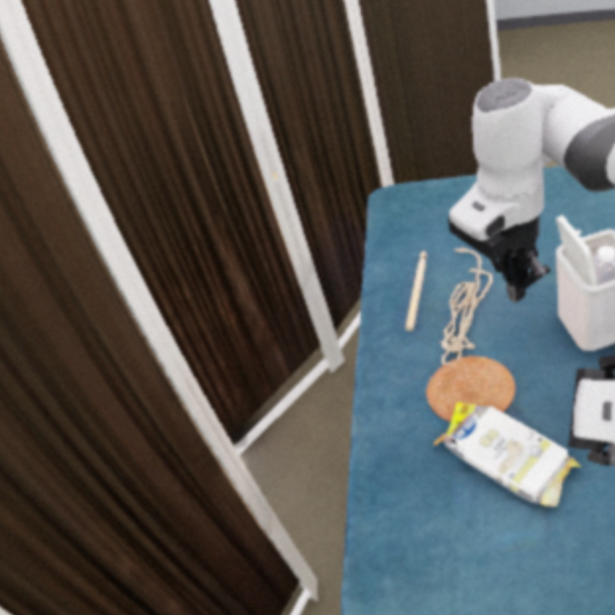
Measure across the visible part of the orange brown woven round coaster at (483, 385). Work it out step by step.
Physical size: about 15.9 cm
Edge pixels: (427, 394), (513, 378)
Apparent size = sqrt((513 - 427)^2 + (394 - 378)^2) = 87 px
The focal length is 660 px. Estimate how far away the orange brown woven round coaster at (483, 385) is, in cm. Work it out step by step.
Depth = focal length * physical size / apparent size = 660 * 15.9 / 87 = 120.6 cm
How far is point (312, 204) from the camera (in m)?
1.95
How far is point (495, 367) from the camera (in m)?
1.21
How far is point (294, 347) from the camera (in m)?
2.05
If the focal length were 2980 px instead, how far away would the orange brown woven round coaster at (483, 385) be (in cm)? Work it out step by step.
Depth = focal length * physical size / apparent size = 2980 * 15.9 / 87 = 544.6 cm
